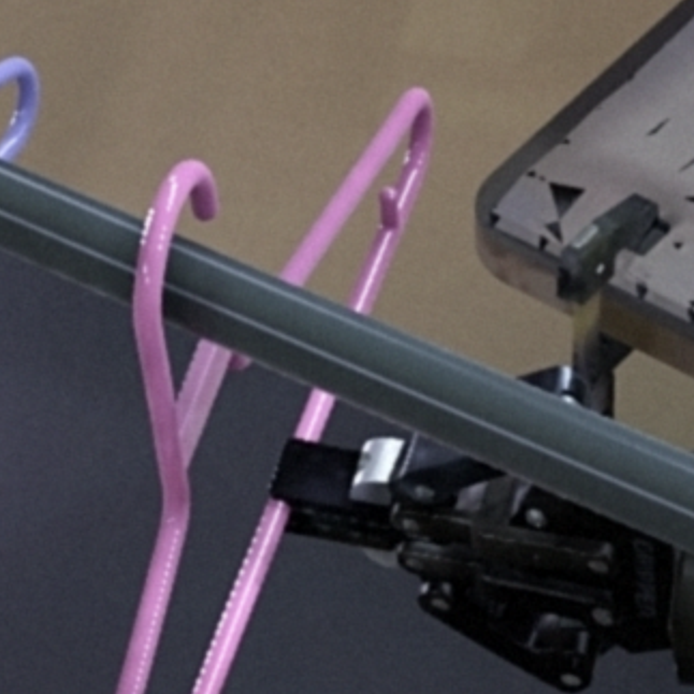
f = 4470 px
the black hanging rod located at (682, 499) depth ... 1.1 metres
farther of pixel (41, 349) and the pink hanger located at (200, 387) ... pixel (41, 349)
pixel (63, 370) range from camera ... 2.2 metres
pixel (226, 394) camera range ... 2.2 metres
